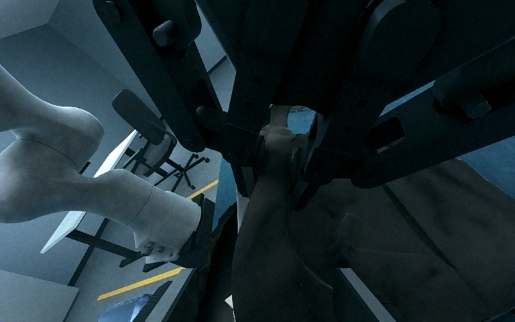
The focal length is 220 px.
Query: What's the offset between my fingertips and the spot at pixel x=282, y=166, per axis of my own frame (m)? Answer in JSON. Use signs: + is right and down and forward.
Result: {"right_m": 0.008, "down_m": -0.056, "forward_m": 0.007}
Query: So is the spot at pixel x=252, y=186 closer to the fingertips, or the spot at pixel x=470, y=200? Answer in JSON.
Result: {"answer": "spot at pixel x=252, y=186"}
